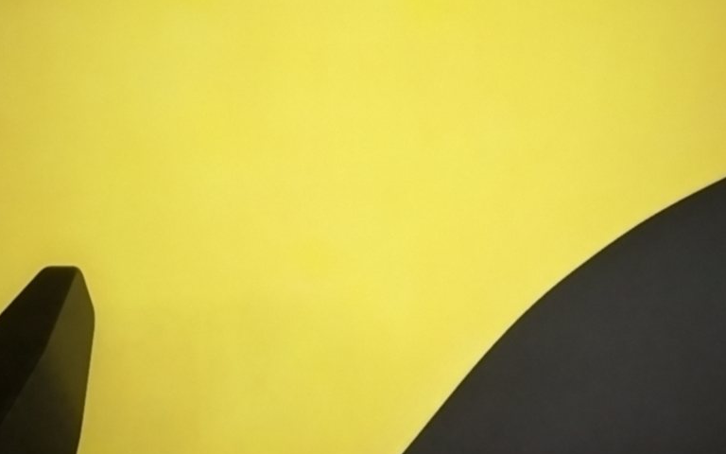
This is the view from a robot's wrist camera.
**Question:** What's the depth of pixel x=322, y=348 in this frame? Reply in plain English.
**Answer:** About 6.9 inches.

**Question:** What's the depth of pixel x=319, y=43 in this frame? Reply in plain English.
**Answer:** About 6.0 inches.

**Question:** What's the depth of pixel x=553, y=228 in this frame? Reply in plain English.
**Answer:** About 6.5 inches.

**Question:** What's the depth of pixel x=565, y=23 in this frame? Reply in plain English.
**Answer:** About 5.9 inches.

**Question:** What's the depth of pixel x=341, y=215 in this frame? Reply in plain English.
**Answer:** About 6.5 inches.

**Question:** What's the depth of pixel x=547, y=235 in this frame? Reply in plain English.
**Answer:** About 6.5 inches.

